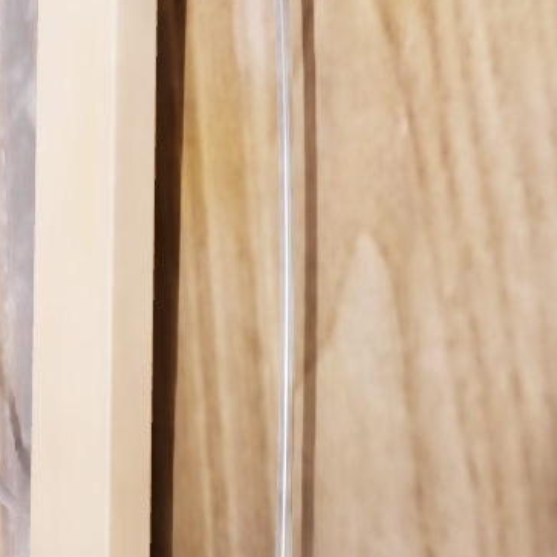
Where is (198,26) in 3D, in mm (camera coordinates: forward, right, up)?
(152, -19, 62)

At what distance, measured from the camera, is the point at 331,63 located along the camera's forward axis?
13.3cm

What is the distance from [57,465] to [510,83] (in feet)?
0.402

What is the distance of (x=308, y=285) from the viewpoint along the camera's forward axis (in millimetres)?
133

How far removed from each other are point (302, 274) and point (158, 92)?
0.063 meters

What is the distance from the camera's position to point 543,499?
107 millimetres

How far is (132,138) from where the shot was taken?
13.2 cm

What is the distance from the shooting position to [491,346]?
113mm

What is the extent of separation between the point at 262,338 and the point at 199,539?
4.9 centimetres

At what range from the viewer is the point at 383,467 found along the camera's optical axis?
123 mm

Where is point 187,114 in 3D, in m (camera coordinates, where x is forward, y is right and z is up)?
(0.153, -0.022, 0.040)

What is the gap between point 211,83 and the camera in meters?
0.149

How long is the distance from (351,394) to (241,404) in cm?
2.7

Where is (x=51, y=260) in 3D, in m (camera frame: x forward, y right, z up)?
(0.140, -0.050, 0.004)

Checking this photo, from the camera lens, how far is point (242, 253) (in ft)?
0.467

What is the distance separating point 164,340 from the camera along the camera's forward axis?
153mm

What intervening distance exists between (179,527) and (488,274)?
0.303 ft

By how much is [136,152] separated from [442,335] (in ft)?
0.243
